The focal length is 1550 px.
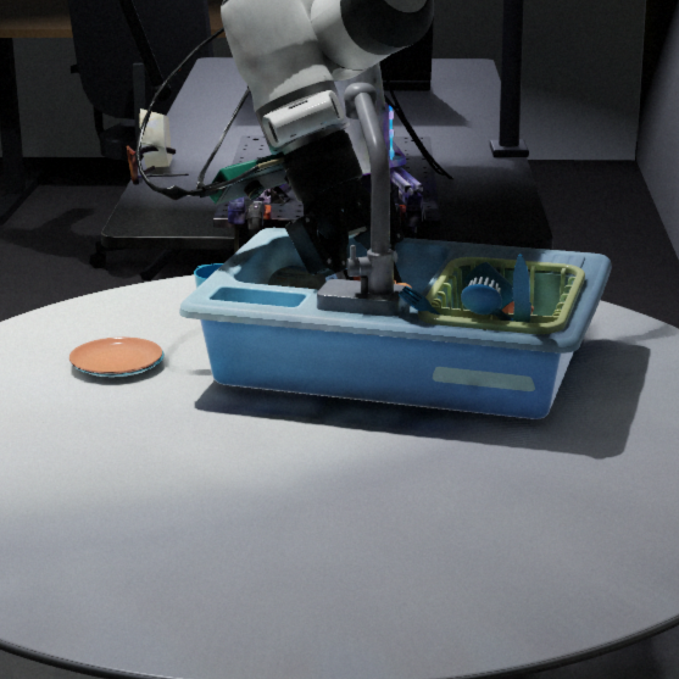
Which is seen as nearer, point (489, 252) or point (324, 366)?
point (324, 366)

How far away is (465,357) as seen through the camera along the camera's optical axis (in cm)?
146.8

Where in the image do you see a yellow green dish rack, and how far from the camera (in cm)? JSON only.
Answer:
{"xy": [536, 326], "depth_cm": 143.3}

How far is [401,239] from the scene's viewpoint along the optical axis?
5.392ft

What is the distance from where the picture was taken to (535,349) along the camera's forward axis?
1423mm

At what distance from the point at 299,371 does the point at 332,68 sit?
32.8 centimetres

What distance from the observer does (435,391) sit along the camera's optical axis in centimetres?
149.6

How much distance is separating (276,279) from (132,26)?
1099 mm

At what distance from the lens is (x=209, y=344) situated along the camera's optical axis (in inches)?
60.84

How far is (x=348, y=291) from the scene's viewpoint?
1498mm

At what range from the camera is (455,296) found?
1.576 meters

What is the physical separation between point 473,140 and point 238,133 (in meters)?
0.390

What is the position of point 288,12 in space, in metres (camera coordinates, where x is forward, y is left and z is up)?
(1.573, 0.052, 0.332)

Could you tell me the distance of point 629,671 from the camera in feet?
9.778

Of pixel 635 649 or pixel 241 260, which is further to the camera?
pixel 635 649

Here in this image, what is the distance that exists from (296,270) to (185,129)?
96.0 centimetres

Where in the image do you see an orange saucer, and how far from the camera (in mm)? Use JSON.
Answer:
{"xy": [105, 357], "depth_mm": 1631}

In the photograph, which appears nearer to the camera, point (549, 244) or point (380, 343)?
point (380, 343)

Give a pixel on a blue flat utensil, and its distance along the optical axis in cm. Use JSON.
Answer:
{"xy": [519, 288], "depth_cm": 143.1}

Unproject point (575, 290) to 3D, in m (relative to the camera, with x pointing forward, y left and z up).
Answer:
(1.518, -0.231, 0.048)
